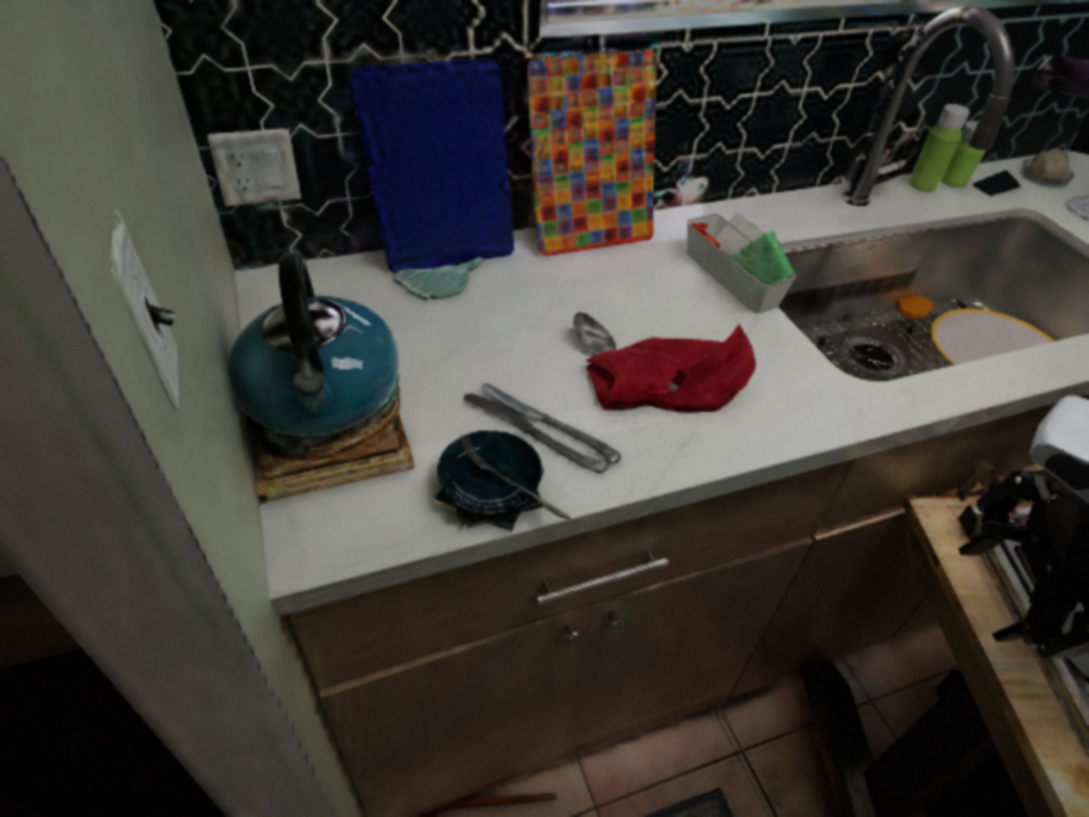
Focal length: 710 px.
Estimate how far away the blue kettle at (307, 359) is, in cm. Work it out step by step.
Actual span ≈ 18.9 cm
Edge pixels: (258, 423), (354, 301)
Span in pixels = √((354 − 258)² + (423 − 301)²) = 155 px
Depth = focal length × actual span ÷ span in pixels = 710 × 18.9 ÷ 155 = 86.6 cm
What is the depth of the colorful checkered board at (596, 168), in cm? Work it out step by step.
Actual span ≈ 31.9 cm
Edge pixels: (591, 54), (601, 248)
Span in pixels = √((601 − 591)² + (248 − 54)²) = 194 px
Depth = focal length × actual span ÷ span in pixels = 710 × 31.9 ÷ 194 = 116.7 cm
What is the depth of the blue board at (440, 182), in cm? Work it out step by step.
Actual span ≈ 31.9 cm
Edge pixels: (423, 63), (452, 265)
Span in pixels = √((452 − 423)² + (265 − 63)²) = 204 px
Depth = focal length × actual span ÷ span in pixels = 710 × 31.9 ÷ 204 = 111.0 cm
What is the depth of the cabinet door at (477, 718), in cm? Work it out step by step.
Actual span ≈ 39.5 cm
Edge pixels: (345, 759), (575, 688)
Span in pixels = √((575 − 345)² + (759 − 688)²) = 241 px
Depth = focal length × actual span ÷ span in pixels = 710 × 39.5 ÷ 241 = 116.4 cm
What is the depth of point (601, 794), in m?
1.503
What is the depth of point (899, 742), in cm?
129.2
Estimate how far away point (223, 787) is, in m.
0.781
